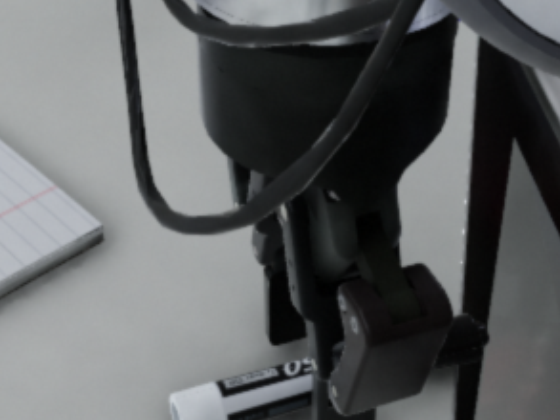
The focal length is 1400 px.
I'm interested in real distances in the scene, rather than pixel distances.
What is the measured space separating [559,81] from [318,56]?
42.5 centimetres

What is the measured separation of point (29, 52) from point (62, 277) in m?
0.161

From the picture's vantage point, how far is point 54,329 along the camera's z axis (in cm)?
54.2

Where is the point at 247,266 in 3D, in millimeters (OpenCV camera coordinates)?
(-13, 23, 567)

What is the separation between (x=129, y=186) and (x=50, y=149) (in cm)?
4.5

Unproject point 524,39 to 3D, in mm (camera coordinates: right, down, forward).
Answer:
(42, -29, 239)

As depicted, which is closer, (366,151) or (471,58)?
(366,151)

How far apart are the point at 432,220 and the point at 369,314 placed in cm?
19.4

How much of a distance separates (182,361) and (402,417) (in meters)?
0.085

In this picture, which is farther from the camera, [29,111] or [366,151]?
[29,111]

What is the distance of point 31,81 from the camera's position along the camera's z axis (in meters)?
0.665

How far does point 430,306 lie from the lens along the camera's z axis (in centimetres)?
40.3

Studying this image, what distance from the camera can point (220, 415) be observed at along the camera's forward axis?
492 mm

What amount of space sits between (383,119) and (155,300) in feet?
0.625

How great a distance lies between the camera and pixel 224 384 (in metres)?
0.498

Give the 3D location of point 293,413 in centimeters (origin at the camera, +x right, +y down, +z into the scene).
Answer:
(0.5, 7.3, 50.9)

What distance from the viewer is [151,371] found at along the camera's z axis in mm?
525

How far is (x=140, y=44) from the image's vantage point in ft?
2.254

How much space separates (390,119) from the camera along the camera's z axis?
1.285 ft

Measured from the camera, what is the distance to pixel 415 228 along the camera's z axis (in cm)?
58.4
